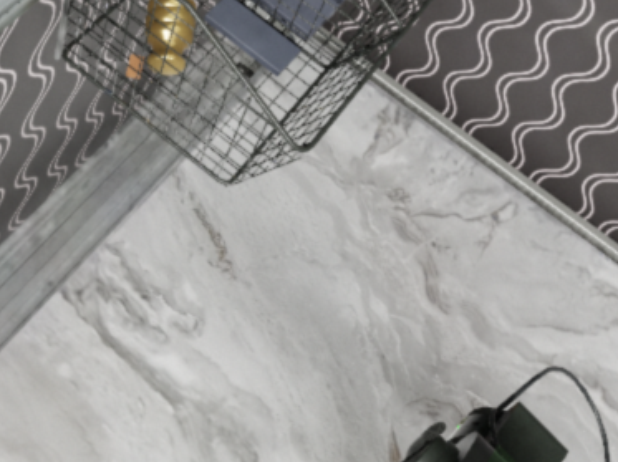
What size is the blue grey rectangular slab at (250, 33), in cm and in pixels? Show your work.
True span ~ 5.7 cm
Opposite edges: (215, 6), (289, 63)
Span in the image = sqrt((289 - 215)**2 + (63 - 6)**2) = 93 px
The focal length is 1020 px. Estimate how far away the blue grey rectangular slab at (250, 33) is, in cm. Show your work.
Depth = focal length * true span / span in the image = 1020 * 5.7 / 93 = 62.5 cm
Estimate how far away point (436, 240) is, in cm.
91.4
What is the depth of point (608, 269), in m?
0.949
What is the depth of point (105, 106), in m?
0.851
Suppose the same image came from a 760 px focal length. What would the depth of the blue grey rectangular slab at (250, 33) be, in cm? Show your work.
Depth = focal length * true span / span in the image = 760 * 5.7 / 93 = 46.6 cm
